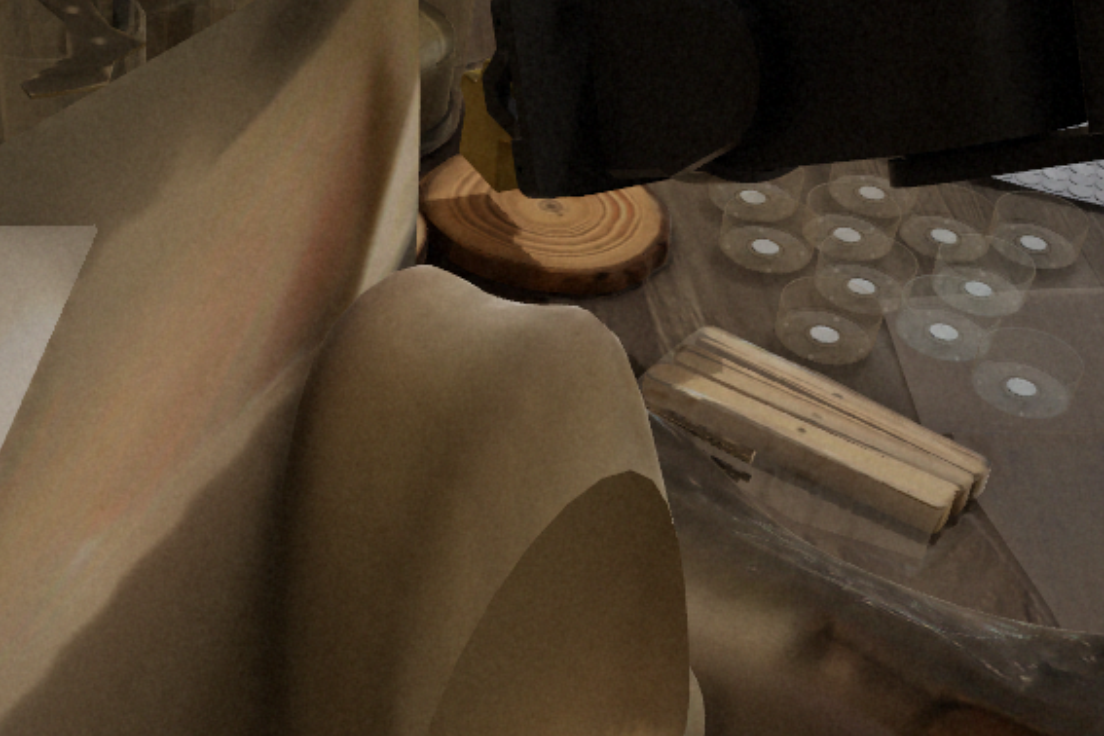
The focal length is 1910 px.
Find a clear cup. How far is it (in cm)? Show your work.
Location: (764, 226)
Edge pixels: (722, 221), (815, 244)
Apparent size = sqrt((815 - 722)^2 + (244 - 221)^2) = 96 px
Actual size ≈ 3.6 cm
Depth = focal length * actual size / apparent size = 1910 * 3.6 / 96 = 71.6 cm
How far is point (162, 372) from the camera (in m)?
0.367
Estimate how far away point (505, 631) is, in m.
0.355
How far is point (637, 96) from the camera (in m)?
0.545
